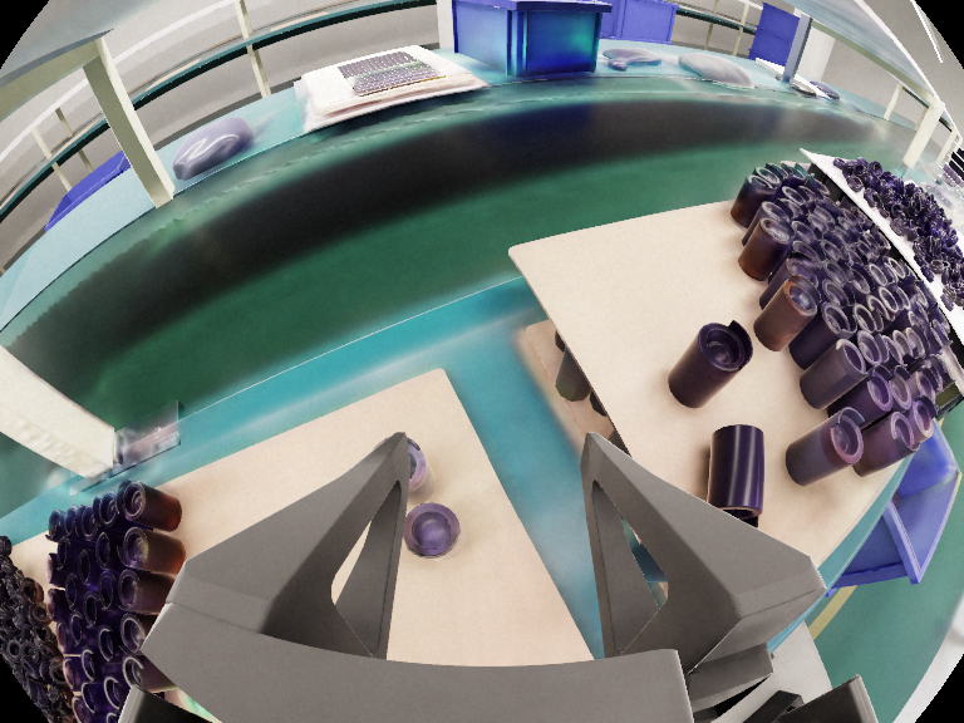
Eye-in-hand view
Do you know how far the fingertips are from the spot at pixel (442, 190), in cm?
38.4 centimeters.
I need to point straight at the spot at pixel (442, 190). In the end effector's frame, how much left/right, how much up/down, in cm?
Left 5.6 centimeters; up 4.7 centimeters.
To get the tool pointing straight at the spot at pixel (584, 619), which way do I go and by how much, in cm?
Right 5.8 centimeters; down 15.5 centimeters.
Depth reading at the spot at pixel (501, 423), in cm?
26.6 centimeters.
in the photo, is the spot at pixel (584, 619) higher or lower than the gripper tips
Lower.
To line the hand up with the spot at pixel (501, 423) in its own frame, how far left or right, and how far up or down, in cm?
Right 0.7 centimeters; down 8.9 centimeters.
